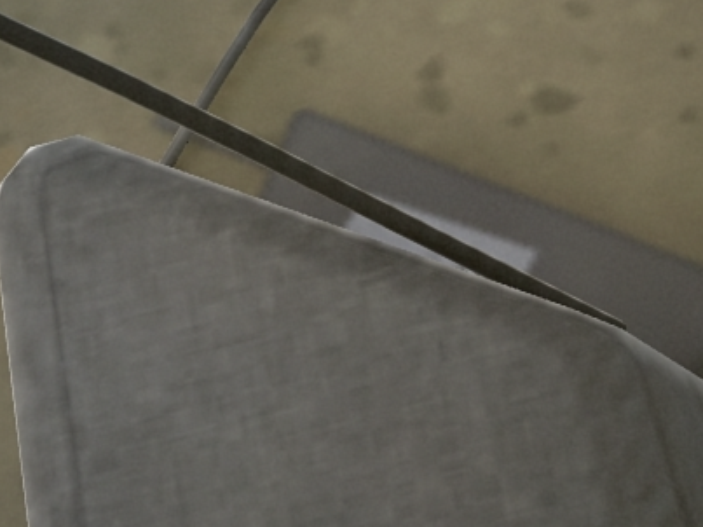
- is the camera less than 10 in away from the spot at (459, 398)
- No.
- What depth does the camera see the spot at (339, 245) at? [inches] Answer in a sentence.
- The photo places the spot at (339, 245) at a depth of 34 in.
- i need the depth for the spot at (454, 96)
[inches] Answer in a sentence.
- Looking through the camera, the spot at (454, 96) is about 38 in away.
